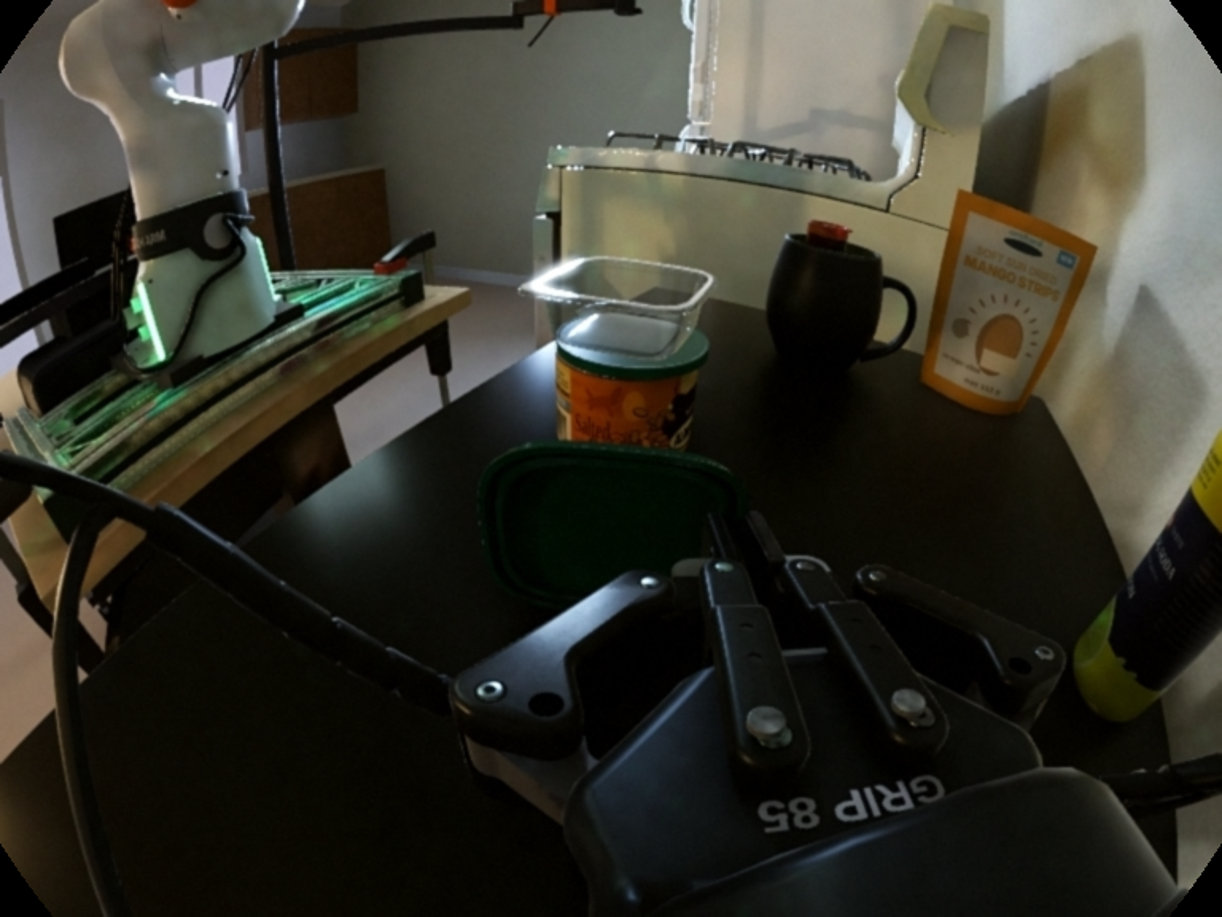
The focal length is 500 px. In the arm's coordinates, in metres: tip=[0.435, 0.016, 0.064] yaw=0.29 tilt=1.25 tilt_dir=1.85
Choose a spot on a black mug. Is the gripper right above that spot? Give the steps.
Black mug: at (810, 320)
Going straight down, the gripper lands at: (702, 634)
Error right in the image ≈ 0.111 m
Error up in the image ≈ 0.255 m
Image right, in the arm's axes = (cos(yaw), sin(yaw)) = (cos(0.29), sin(0.29)) = (0.958, 0.286)
Image up, in the arm's axes = (-sin(yaw), cos(yaw)) = (-0.286, 0.958)
Move = error right × image right + error up × image up = 0.111 × (0.958, 0.286) + 0.255 × (-0.286, 0.958) = (0.033, 0.276) m
Goal = tip + move = (0.435, 0.016) + (0.033, 0.276) = (0.468, 0.292) m
Distance to move = √(0.033² + 0.276²) = 0.278 m
Lined up (within 0.02 m)? 0.278 ≥ 0.02, so no
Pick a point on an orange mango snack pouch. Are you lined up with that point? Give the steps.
Orange mango snack pouch: at (982, 339)
Going straight down, the gripper lands at: (702, 634)
Error right in the image ≈ 0.284 m
Error up in the image ≈ 0.245 m
Image right, in the arm's axes = (cos(yaw), sin(yaw)) = (cos(0.29), sin(0.29)) = (0.958, 0.286)
Image up, in the arm's axes = (-sin(yaw), cos(yaw)) = (-0.286, 0.958)
Move = error right × image right + error up × image up = 0.284 × (0.958, 0.286) + 0.245 × (-0.286, 0.958) = (0.202, 0.316) m
Goal = tip + move = (0.435, 0.016) + (0.202, 0.316) = (0.637, 0.332) m
Distance to move = √(0.202² + 0.316²) = 0.375 m
Lined up (within 0.02 m)? 0.375 ≥ 0.02, so no
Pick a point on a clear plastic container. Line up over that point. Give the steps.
Clear plastic container: at (589, 298)
Going straight down, the gripper lands at: (702, 634)
Error right in the image ≈ -0.056 m
Error up in the image ≈ 0.110 m
Image right, in the arm's axes = (cos(yaw), sin(yaw)) = (cos(0.29), sin(0.29)) = (0.958, 0.286)
Image up, in the arm's axes = (-sin(yaw), cos(yaw)) = (-0.286, 0.958)
Move = error right × image right + error up × image up = -0.056 × (0.958, 0.286) + 0.110 × (-0.286, 0.958) = (-0.085, 0.089) m
Goal = tip + move = (0.435, 0.016) + (-0.085, 0.089) = (0.350, 0.105) m
Distance to move = √((-0.085)² + 0.089²) = 0.123 m
Lined up before the move (within 0.02 m)? 0.123 ≥ 0.02, so no
